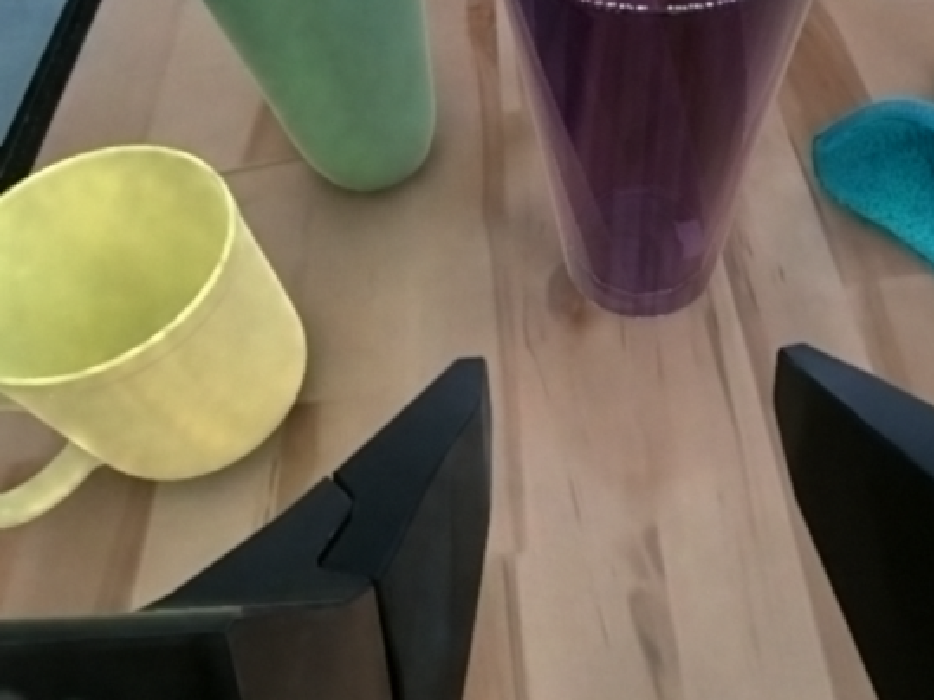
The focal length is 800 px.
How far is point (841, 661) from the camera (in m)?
0.24
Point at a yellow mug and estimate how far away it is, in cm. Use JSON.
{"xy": [196, 359], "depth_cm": 22.9}
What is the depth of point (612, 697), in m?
0.24
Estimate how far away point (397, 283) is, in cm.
33.1
